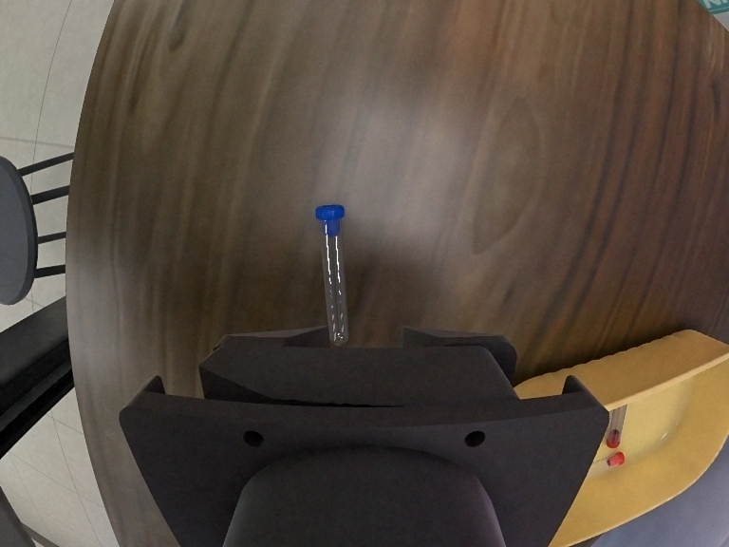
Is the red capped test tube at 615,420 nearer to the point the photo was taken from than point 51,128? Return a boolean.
True
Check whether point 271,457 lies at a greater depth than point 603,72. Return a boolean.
False
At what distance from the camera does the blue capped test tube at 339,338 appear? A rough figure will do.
8 inches.
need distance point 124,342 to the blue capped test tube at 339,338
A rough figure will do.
6 inches.
